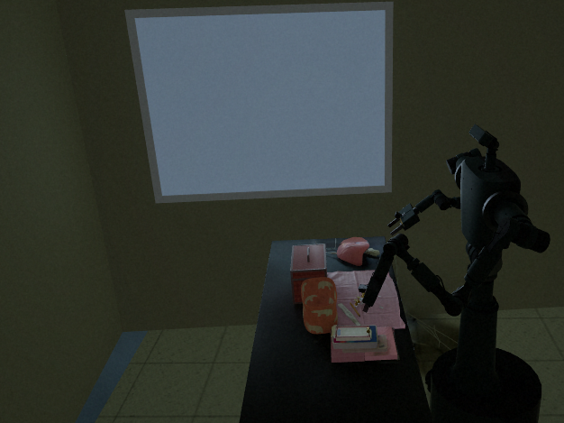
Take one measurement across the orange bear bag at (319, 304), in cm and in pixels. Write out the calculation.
Real span ≈ 12.6 cm
Opposite edges: (302, 306), (335, 304)
Span in pixels = √((335 - 302)² + (306 - 304)²) = 33 px
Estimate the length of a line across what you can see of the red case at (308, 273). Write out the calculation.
Real span ≈ 15.2 cm
Opposite edges: (290, 274), (327, 272)
Span in pixels = √((327 - 290)² + (274 - 272)²) = 37 px
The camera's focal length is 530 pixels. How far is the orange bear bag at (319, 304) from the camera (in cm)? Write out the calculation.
Depth = focal length × real span / span in pixels = 530 × 12.6 / 33 = 202.4 cm
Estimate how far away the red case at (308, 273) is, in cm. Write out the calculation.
Depth = focal length × real span / span in pixels = 530 × 15.2 / 37 = 217.7 cm
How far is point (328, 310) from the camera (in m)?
1.997
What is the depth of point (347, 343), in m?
1.880
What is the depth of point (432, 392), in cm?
243.2
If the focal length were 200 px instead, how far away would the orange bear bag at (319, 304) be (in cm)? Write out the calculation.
Depth = focal length × real span / span in pixels = 200 × 12.6 / 33 = 76.4 cm
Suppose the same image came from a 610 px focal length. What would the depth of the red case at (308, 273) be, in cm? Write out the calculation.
Depth = focal length × real span / span in pixels = 610 × 15.2 / 37 = 250.6 cm
